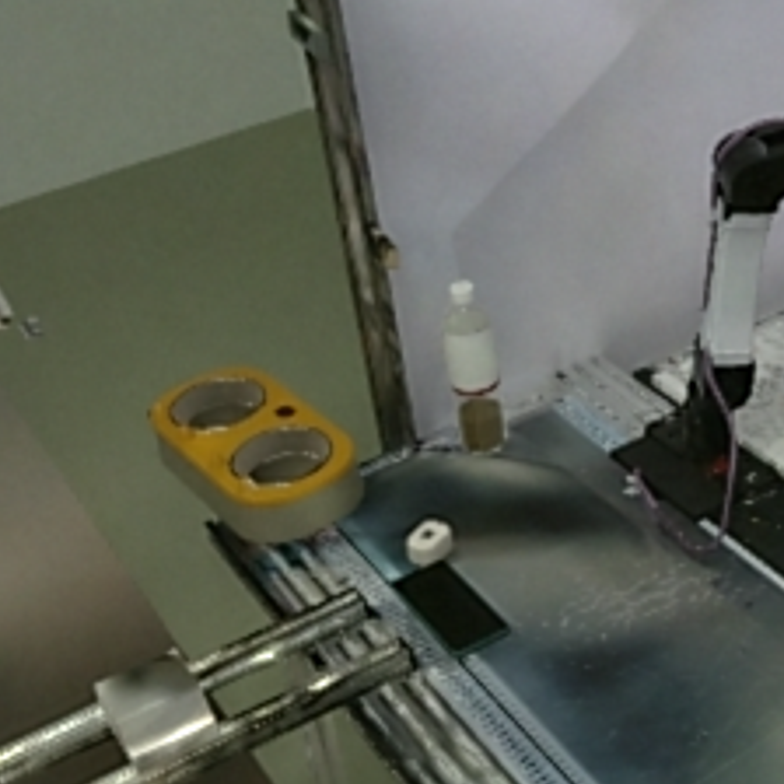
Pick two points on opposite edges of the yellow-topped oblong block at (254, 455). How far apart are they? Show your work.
Physical size ≈ 18.8 cm
Opposite edges: (207, 506), (303, 403)
Size in pixels = √((303 − 207)² + (506 − 403)²) = 141 px
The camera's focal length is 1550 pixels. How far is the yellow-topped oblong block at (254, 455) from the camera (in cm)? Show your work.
Distance = focal length × physical size / size in pixels = 1550 × 18.8 / 141 = 206.7 cm
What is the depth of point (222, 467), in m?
1.937
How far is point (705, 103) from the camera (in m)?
2.092
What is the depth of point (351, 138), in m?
1.819
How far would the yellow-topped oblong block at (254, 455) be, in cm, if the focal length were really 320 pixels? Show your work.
Distance = focal length × physical size / size in pixels = 320 × 18.8 / 141 = 42.7 cm
